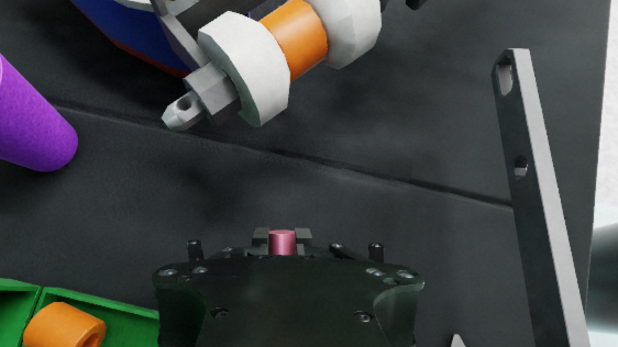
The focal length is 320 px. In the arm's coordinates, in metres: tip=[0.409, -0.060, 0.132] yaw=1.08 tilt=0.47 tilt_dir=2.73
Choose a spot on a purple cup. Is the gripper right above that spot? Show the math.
Purple cup: at (6, 102)
Going straight down, the gripper lands at: (283, 254)
Gap right in the picture ≈ -0.157 m
Gap up in the picture ≈ 0.078 m
Picture right, in the arm's axes = (cos(yaw), sin(yaw)) = (cos(1.08), sin(1.08)) = (0.471, 0.882)
Picture up, in the arm's axes = (-sin(yaw), cos(yaw)) = (-0.882, 0.471)
Move = gap right · picture right + gap up · picture up = -0.157 · (0.471, 0.882) + 0.078 · (-0.882, 0.471) = (-0.143, -0.102) m
New position = tip + move = (0.409, -0.060) + (-0.143, -0.102) = (0.266, -0.162) m
Distance to move = √((-0.143)² + (-0.102)²) = 0.176 m
Lined up (within 0.02 m)? 0.176 ≥ 0.02, so no
